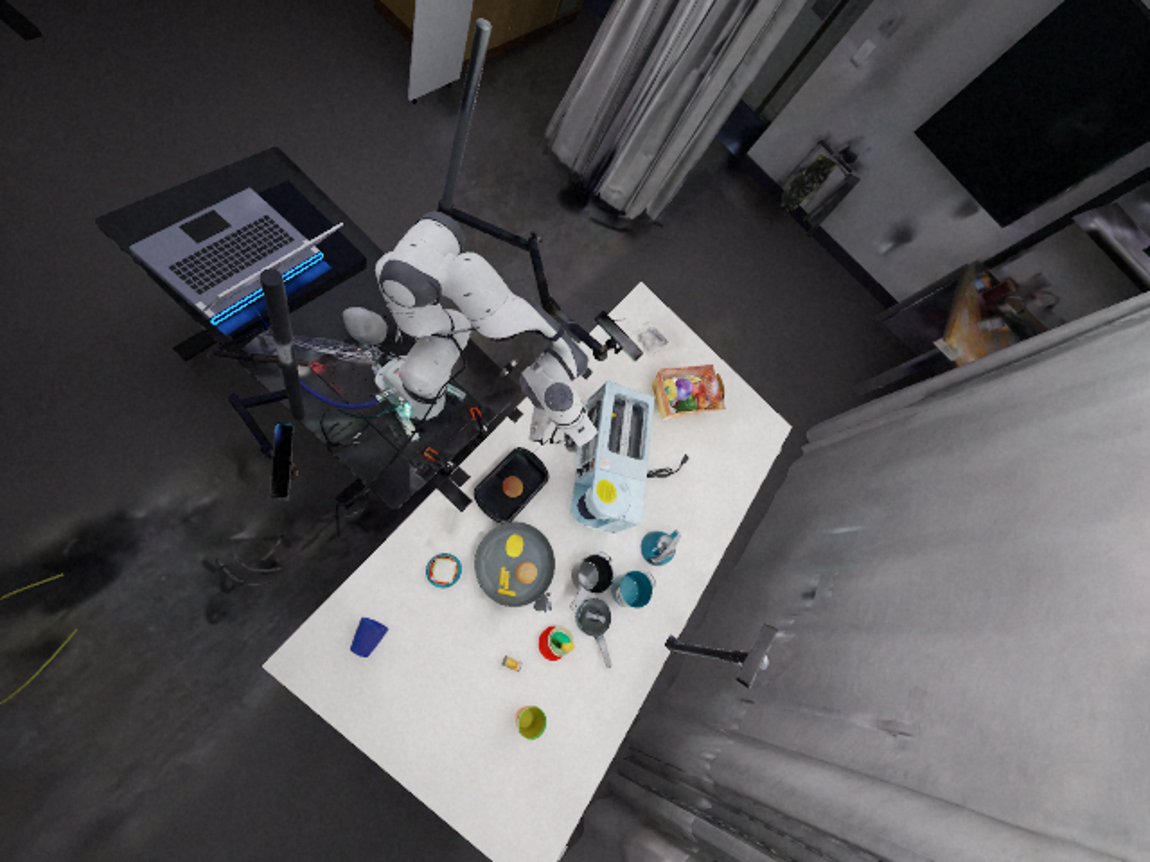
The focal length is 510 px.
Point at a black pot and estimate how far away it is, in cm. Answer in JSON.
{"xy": [588, 577], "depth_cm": 163.2}
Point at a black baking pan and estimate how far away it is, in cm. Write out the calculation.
Position in the image: (530, 466)
Endpoints: (484, 513), (539, 458)
Apparent size = sqrt((539 - 484)^2 + (513 - 458)^2) = 78 px
True size: about 25.6 cm
Depth = focal length * true size / apparent size = 510 * 25.6 / 78 = 167.4 cm
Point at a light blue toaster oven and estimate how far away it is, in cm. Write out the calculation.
Position in the image: (617, 485)
Endpoints: (602, 531), (626, 388)
Apparent size = sqrt((626 - 602)^2 + (531 - 388)^2) = 145 px
True size: about 47.4 cm
Depth = focal length * true size / apparent size = 510 * 47.4 / 145 = 166.7 cm
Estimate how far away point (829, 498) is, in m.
2.51
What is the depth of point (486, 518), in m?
1.57
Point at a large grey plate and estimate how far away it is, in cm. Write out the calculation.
Position in the image: (534, 537)
Endpoints: (514, 520), (514, 606)
Apparent size = 606 - 520 = 86 px
True size: about 25.2 cm
Depth = focal length * true size / apparent size = 510 * 25.2 / 86 = 149.4 cm
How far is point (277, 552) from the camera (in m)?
1.97
